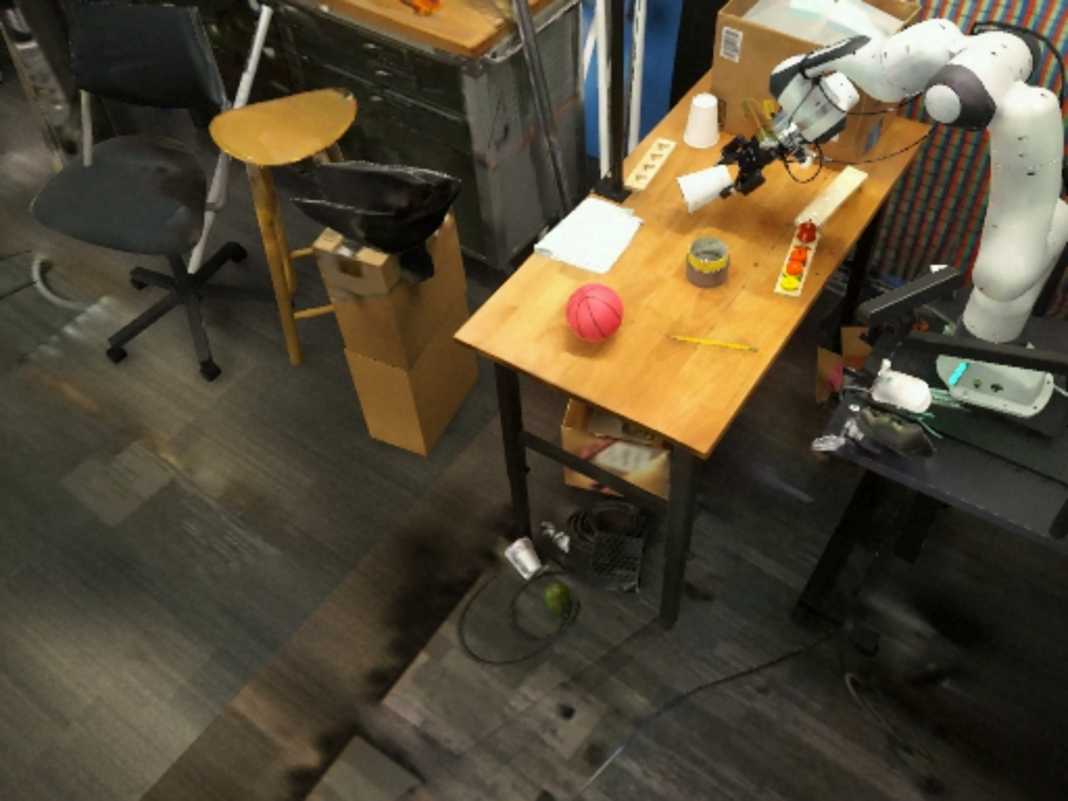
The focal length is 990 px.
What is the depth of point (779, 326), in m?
2.06
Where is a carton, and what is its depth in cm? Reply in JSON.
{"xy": [389, 389], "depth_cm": 278.1}
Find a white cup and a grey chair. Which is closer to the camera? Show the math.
White cup: pixel (706, 184), depth ≈ 218.5 cm
Grey chair: pixel (94, 203), depth ≈ 296.2 cm
Compare the depths: 218.5 < 296.2
Closer: white cup
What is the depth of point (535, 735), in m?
2.40
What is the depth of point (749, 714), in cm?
240.0
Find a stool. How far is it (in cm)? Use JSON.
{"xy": [288, 132], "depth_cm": 281.3}
